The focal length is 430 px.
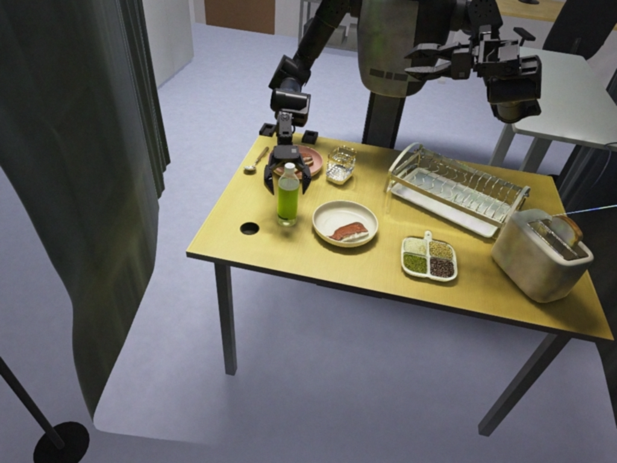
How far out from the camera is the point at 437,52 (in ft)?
3.624

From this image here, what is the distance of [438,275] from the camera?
1.240 metres

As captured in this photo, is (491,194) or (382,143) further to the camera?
(382,143)

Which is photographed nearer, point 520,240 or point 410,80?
point 520,240

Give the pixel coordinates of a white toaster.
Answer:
(547,280)

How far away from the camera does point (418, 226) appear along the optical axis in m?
1.418

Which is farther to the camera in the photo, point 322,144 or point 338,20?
point 322,144

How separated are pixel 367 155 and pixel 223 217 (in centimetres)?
67.6

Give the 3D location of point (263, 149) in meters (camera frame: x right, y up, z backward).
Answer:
(-0.180, 0.329, -1.706)

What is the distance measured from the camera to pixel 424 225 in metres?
1.423

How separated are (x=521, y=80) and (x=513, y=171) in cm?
70.4

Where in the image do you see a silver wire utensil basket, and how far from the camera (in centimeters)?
[335,173], 159.3 centimeters

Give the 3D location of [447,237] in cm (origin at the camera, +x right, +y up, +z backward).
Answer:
(45.2, -2.1, -138.6)

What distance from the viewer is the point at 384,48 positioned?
141.1 cm

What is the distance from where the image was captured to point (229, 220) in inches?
53.91

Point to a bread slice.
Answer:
(573, 237)

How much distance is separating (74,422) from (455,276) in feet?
4.810

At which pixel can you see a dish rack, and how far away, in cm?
(492, 222), 134.4 cm

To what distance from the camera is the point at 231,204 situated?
56.37 inches

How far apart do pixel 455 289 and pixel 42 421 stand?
4.480 ft

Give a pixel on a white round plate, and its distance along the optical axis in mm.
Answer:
[322,219], 1402 mm

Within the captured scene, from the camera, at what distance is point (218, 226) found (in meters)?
1.342
